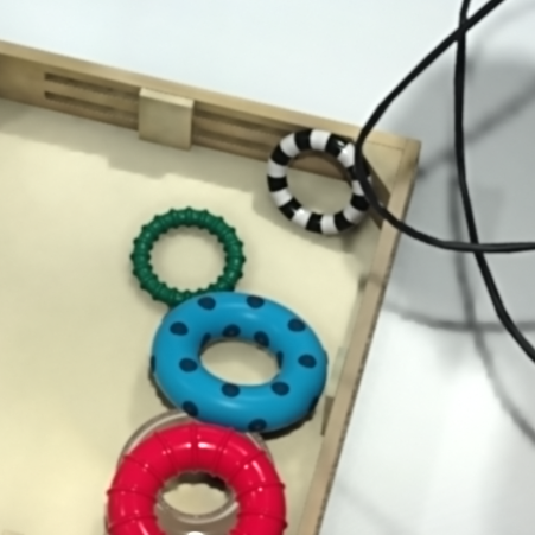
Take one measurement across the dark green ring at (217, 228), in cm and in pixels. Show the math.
Real size ≈ 6.1 cm
Edge pixels: (133, 268), (240, 239)
Apparent size = √((240 - 133)² + (268 - 239)²) = 111 px
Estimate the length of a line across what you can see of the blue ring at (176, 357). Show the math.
Real size ≈ 9.4 cm
Edge pixels: (153, 338), (326, 384)
Apparent size = √((326 - 153)² + (384 - 338)²) = 179 px
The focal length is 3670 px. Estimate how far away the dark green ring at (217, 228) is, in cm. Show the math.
Distance from the camera = focal length · real size / apparent size = 3670 · 6.1 / 111 = 201.7 cm
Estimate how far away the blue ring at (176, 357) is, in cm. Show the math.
Distance from the camera = focal length · real size / apparent size = 3670 · 9.4 / 179 = 192.7 cm
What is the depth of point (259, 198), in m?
2.023
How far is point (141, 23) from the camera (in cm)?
208.1
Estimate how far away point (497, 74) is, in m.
2.072
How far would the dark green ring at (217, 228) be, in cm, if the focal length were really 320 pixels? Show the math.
Distance from the camera = focal length · real size / apparent size = 320 · 6.1 / 111 = 17.6 cm
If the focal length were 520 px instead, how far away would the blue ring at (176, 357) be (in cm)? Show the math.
Distance from the camera = focal length · real size / apparent size = 520 · 9.4 / 179 = 27.3 cm
